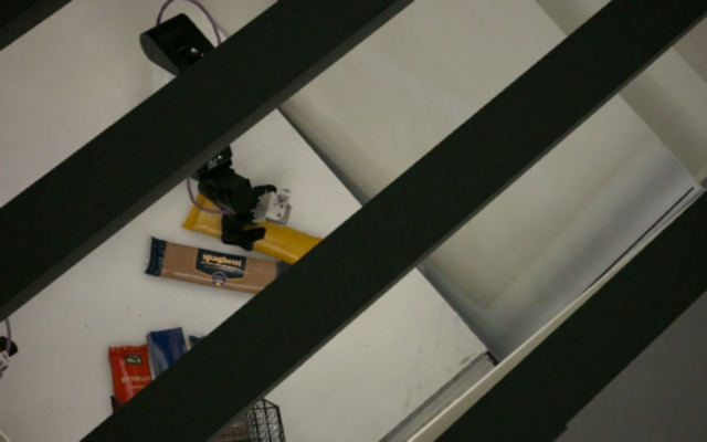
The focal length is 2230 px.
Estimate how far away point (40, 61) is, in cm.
451.4
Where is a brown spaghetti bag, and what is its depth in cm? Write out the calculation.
Pixel: (189, 269)
Endpoints: (212, 287), (220, 252)
Size in pixels = √((220 - 212)² + (287 - 252)²) = 36 px
True size ≈ 7.3 cm
Distance from the camera = focal length · true size / size in pixels = 2230 · 7.3 / 36 = 452.2 cm
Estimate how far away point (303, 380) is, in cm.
441.4
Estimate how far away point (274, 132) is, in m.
4.611
